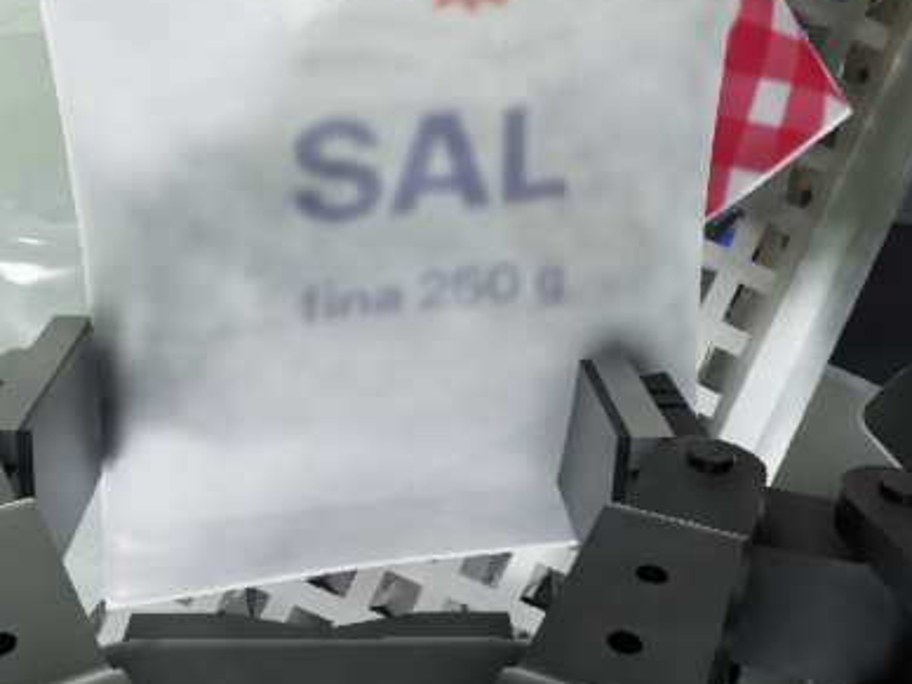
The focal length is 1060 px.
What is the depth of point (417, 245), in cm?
13.2
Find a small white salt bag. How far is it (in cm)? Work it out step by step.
Pixel: (428, 208)
Opposite edges: (77, 226), (707, 195)
Apparent size = √((707 − 77)² + (226 − 195)²) = 631 px
Physical size ≈ 8.3 cm
Depth = focal length × physical size / apparent size = 1060 × 8.3 / 631 = 13.9 cm
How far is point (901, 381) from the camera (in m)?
0.25
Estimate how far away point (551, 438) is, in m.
0.14
